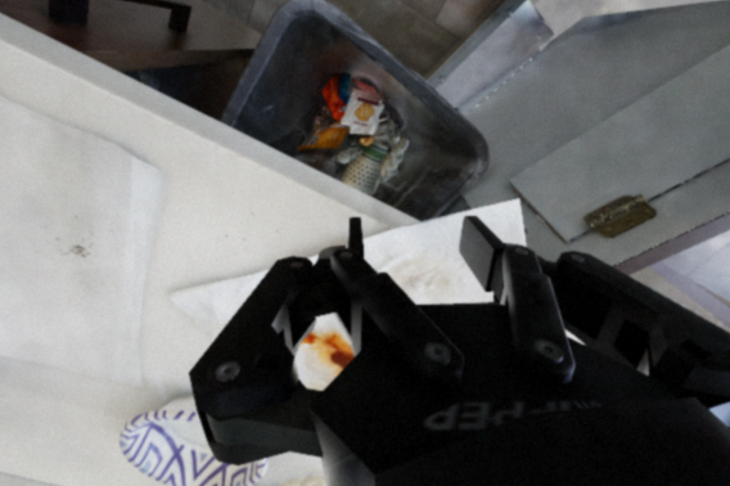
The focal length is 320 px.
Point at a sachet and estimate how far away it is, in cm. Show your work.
Location: (357, 107)
Edges: (346, 109), (380, 121)
Size in pixels = sqrt((380 - 346)^2 + (121 - 109)^2) = 36 px
True size: about 7.2 cm
Depth = focal length * true size / size in pixels = 320 * 7.2 / 36 = 64.0 cm
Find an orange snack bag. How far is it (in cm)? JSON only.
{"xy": [336, 136], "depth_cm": 65.0}
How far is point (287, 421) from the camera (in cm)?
7.2
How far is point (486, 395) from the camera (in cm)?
7.0
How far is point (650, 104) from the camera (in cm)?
40.0
